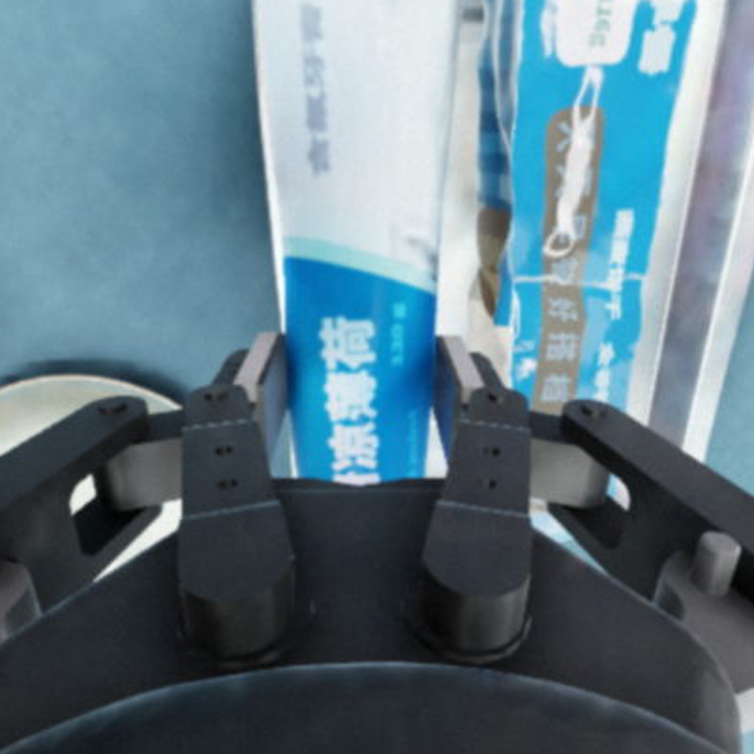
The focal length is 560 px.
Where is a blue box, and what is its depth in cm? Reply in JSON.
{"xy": [599, 6], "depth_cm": 15.1}
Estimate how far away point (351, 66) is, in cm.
13.1
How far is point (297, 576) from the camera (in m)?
0.069
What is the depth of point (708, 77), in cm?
20.5
